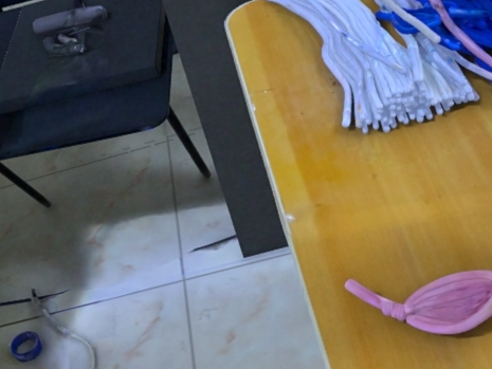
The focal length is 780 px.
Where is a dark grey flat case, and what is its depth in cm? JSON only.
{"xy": [70, 33], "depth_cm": 124.7}
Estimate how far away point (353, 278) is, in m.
0.571
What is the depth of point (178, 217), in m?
1.396
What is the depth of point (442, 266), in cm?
55.5
